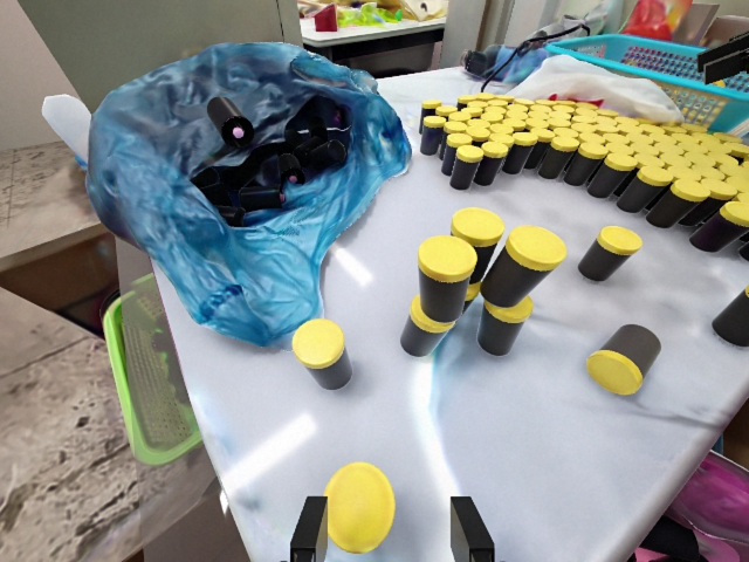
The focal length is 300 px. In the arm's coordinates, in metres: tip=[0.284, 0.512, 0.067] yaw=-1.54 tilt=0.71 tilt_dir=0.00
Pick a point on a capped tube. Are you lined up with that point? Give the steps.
Capped tube: pixel (359, 507)
Going straight down, the gripper lands at: (385, 532)
Gap right in the image ≈ -0.011 m
Gap up in the image ≈ 0.008 m
Image right, in the arm's axes = (cos(yaw), sin(yaw)) = (cos(-1.54), sin(-1.54)) = (0.031, -1.000)
Image up, in the arm's axes = (-sin(yaw), cos(yaw)) = (1.000, 0.031)
Move = gap right × image right + gap up × image up = -0.011 × (0.031, -1.000) + 0.008 × (1.000, 0.031) = (0.008, 0.011) m
New position = tip + move = (0.284, 0.512) + (0.008, 0.011) = (0.292, 0.523) m
Distance to move = √(0.008² + 0.011²) = 0.014 m
Lined up (within 0.02 m)? 0.014 < 0.02, so yes
